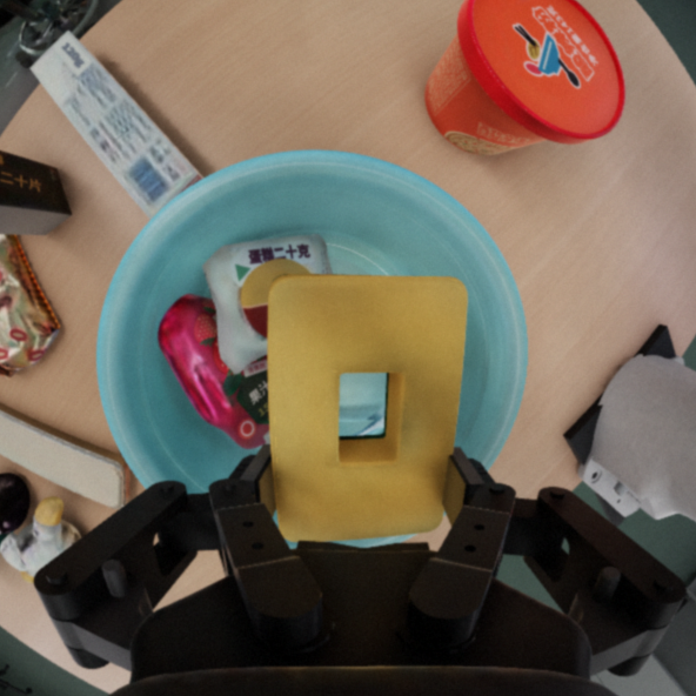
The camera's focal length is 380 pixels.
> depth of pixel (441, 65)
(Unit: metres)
About 0.198 m.
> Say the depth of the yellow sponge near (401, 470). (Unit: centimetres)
About 13.3 cm.
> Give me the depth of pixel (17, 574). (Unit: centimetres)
About 29.4 cm.
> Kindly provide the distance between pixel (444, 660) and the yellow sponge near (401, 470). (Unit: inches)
About 3.5 in.
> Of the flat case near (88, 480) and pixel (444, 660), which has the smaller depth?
Pixel (444, 660).
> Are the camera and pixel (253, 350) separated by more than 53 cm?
No.
